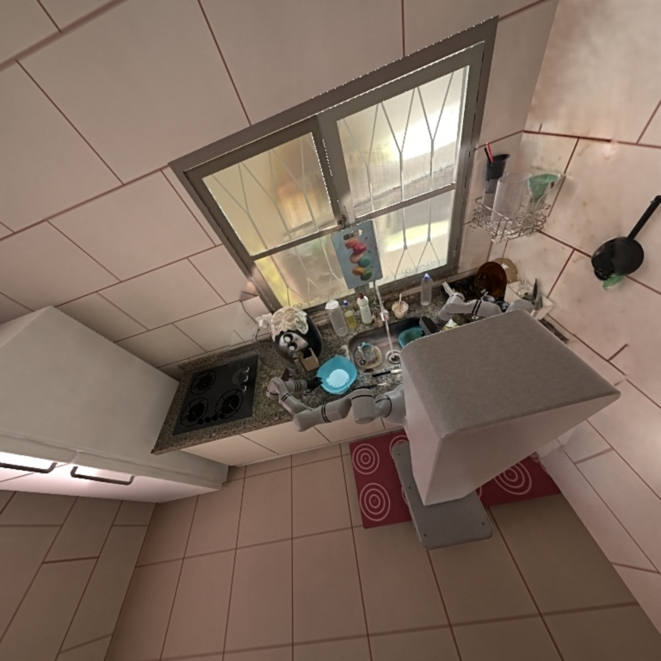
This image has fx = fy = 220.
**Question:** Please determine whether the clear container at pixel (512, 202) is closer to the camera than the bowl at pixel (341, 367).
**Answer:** yes

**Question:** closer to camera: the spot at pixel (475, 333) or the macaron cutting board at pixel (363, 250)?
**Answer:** the spot at pixel (475, 333)

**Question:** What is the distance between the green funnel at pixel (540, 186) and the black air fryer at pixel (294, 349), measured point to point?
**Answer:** around 1.29 metres

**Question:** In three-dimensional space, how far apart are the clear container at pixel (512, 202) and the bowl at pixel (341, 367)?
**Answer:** around 1.11 metres

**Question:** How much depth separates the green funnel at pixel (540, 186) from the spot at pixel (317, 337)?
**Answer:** around 0.51 metres

